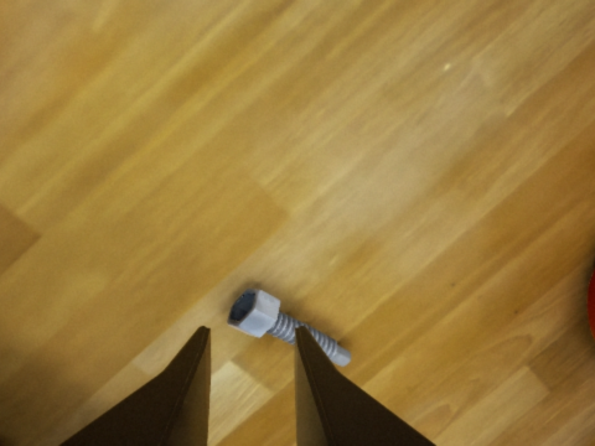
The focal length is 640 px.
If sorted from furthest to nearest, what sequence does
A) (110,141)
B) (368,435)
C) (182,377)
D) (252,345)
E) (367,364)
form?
(367,364) > (252,345) > (110,141) > (182,377) > (368,435)

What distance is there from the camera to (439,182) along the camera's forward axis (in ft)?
0.74

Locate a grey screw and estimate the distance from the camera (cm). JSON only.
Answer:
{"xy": [243, 312], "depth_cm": 21.9}

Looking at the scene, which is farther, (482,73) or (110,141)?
(482,73)

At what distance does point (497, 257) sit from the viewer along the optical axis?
251 mm

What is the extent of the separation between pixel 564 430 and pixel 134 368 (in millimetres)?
213

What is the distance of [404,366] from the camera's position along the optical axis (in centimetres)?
26.1

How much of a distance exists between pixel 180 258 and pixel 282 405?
0.263 ft

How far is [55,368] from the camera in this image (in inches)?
8.25

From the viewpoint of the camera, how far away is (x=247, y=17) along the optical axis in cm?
18.0

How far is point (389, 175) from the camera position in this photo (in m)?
0.22

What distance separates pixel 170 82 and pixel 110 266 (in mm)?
62

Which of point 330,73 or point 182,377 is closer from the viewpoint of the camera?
point 182,377

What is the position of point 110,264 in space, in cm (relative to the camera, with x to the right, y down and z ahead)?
(-5.9, 1.3, 20.0)

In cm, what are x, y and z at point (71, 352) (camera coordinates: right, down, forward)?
(-7.5, 4.3, 20.9)

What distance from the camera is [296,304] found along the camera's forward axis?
23.0cm

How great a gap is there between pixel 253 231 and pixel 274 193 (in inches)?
0.57

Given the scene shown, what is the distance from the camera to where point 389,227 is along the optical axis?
228 mm
